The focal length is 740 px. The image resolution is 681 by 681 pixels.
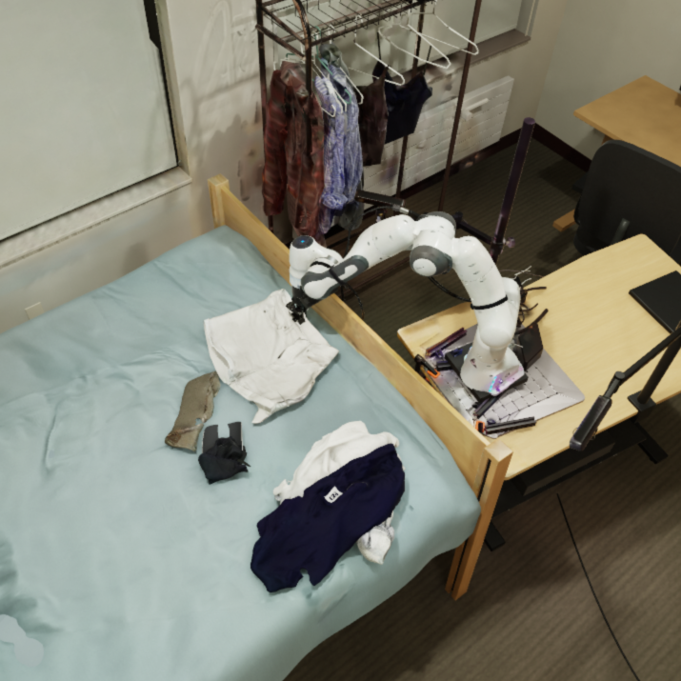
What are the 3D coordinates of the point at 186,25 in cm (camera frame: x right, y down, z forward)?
(-58.3, -119.2, 278.6)

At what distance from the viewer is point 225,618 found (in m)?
2.014

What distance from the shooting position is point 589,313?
2.830m

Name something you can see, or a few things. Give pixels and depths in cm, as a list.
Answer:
- black cap (216,464): 225.6 cm
- white crumpled cloth (321,461): 219.3 cm
- navy blue garment (363,499): 212.2 cm
- crumpled shirt (375,550): 210.0 cm
- brown cloth (203,395): 245.5 cm
- white shorts (268,337): 262.6 cm

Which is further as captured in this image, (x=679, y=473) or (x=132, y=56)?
(x=679, y=473)

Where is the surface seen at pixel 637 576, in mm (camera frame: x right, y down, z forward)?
(1199, 953, 2990)

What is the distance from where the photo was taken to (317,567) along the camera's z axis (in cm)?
207.3

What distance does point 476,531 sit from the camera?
247.0cm

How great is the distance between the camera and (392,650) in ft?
9.072

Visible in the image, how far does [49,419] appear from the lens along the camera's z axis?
2416 millimetres

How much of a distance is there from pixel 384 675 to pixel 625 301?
168.0cm

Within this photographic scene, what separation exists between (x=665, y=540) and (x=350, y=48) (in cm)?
261.6

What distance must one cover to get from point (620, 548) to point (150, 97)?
2.674 metres

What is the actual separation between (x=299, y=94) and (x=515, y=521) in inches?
76.40

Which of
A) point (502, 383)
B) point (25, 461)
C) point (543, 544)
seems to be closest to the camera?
point (25, 461)

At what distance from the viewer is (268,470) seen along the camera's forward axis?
7.611 ft

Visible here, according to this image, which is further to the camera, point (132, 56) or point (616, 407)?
point (132, 56)

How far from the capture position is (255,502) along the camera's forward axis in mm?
2243
